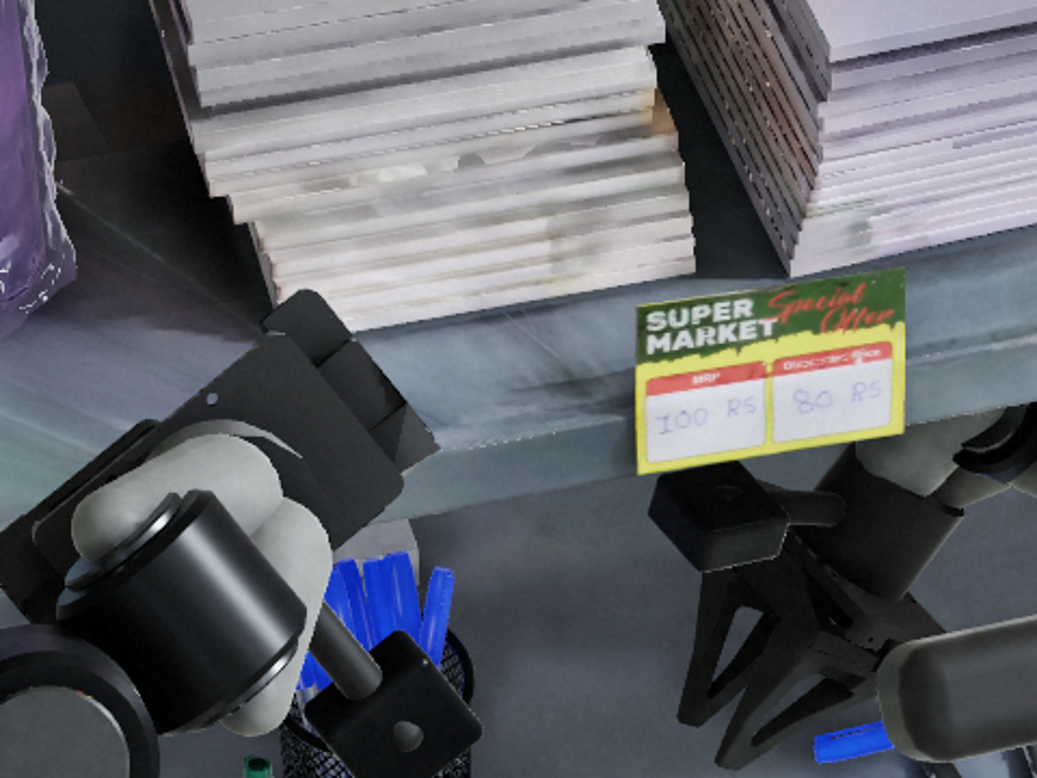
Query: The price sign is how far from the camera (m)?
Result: 1.66 meters
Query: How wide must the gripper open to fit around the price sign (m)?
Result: 0.10 meters
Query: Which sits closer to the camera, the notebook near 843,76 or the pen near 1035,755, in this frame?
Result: The notebook
